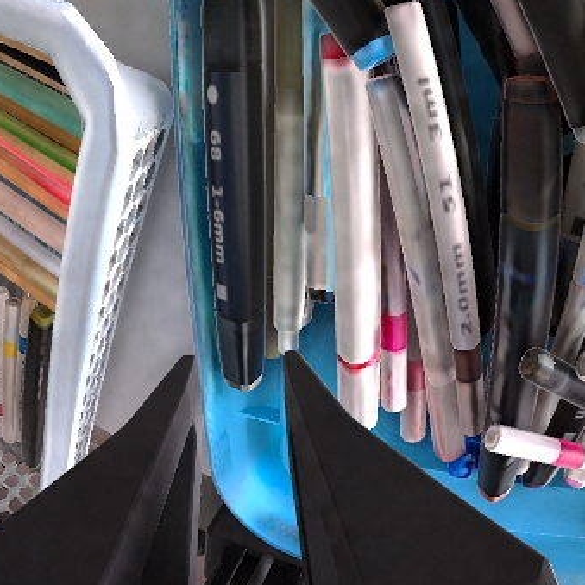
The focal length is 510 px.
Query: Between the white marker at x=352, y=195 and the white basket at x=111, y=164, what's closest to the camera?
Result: The white basket
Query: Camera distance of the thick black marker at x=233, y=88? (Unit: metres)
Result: 0.136m
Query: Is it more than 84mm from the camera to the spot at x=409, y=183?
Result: Yes
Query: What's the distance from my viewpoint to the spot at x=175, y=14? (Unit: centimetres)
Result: 13.8cm
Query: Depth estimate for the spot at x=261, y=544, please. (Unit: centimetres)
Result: 52.7cm
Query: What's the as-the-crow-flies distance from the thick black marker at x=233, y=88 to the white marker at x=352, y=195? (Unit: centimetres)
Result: 4.6cm
